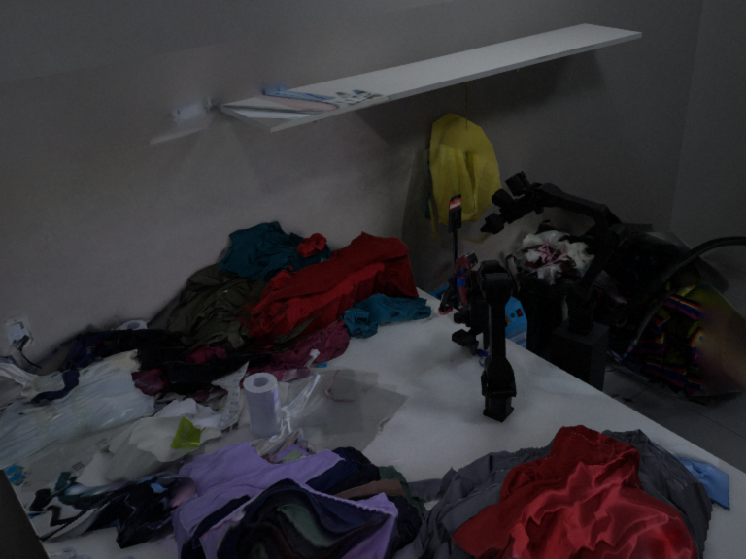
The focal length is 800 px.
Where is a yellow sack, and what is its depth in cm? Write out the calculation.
Pixel: (466, 168)
Opposite edges: (429, 159), (493, 148)
Apparent size = sqrt((493 - 429)^2 + (159 - 148)^2) = 65 px
True size ≈ 25.2 cm
Distance = focal length * true size / apparent size = 800 * 25.2 / 65 = 310.2 cm
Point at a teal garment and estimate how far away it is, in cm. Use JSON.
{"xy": [391, 309], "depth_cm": 267.3}
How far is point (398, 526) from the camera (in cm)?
176.4
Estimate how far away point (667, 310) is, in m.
3.630
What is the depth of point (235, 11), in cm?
247.2
